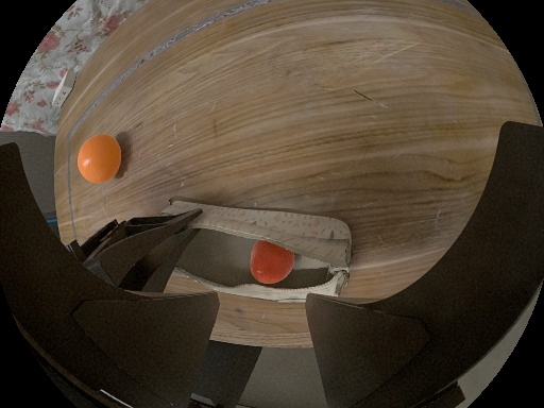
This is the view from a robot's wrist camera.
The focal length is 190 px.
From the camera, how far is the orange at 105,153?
19.2 cm
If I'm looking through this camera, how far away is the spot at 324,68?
16.3 cm
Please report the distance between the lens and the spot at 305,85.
17.0 cm
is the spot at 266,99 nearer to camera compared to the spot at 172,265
no
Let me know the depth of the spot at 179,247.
14.8 cm
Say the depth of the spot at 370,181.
16.5 cm
